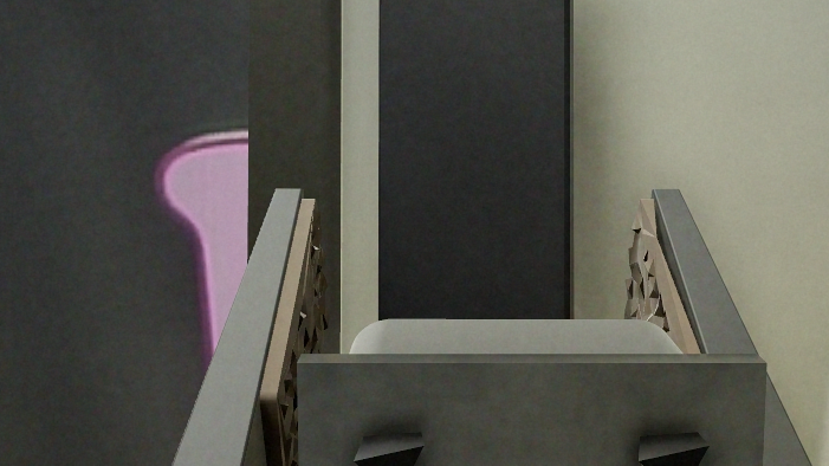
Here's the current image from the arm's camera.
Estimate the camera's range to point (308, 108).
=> 0.210 m
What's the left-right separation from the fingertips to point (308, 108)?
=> 0.031 m left
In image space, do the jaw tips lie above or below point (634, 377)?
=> above
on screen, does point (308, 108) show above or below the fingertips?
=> above
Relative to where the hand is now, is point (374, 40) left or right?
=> left
